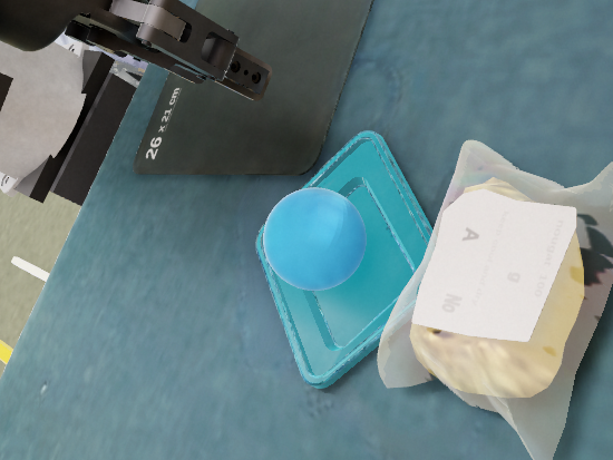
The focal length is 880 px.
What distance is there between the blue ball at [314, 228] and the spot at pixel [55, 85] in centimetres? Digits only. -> 50.2
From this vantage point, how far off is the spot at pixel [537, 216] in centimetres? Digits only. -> 42.9
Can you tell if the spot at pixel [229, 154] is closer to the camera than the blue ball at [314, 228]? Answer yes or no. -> no
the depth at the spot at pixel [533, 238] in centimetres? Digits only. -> 42.6
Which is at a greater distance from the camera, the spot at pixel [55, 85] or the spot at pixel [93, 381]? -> spot at pixel [55, 85]
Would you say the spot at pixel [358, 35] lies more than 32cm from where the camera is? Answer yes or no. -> yes
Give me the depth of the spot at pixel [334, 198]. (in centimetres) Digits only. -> 52.2
